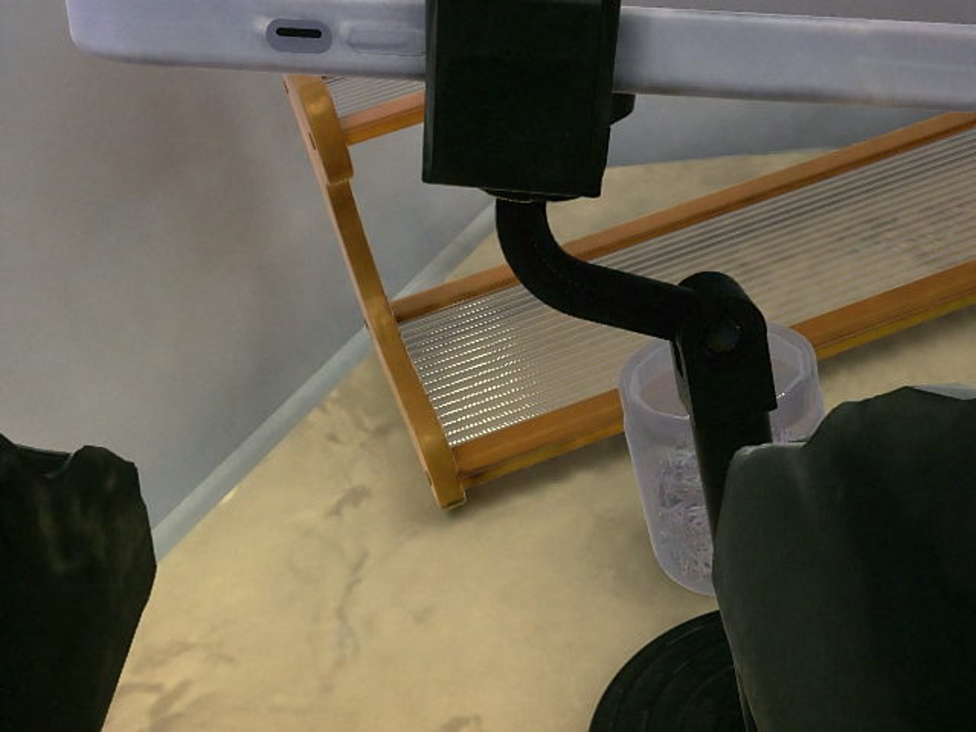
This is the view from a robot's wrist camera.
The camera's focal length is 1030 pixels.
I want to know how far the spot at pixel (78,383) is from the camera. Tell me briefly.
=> Its depth is about 47.2 centimetres.
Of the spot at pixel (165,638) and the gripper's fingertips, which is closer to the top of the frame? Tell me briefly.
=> The gripper's fingertips are closer to the top edge than the spot at pixel (165,638).
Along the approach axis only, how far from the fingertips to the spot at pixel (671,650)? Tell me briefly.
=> The spot at pixel (671,650): 15.2 centimetres.
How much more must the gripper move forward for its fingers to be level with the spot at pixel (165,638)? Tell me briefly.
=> Close to 22.2 centimetres.
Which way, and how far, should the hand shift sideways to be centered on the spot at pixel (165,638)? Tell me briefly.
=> 12.6 centimetres to the left, approximately.
